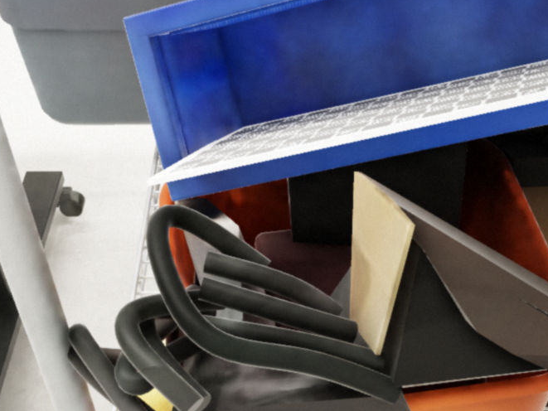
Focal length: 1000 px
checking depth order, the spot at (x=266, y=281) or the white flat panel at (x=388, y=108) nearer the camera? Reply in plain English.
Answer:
The spot at (x=266, y=281).
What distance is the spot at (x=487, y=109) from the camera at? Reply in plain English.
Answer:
That's 0.58 m.
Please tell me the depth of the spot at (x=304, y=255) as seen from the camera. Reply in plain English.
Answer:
0.79 m, roughly.
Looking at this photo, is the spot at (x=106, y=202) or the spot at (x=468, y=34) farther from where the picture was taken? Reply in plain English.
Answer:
The spot at (x=106, y=202) lies farther out.
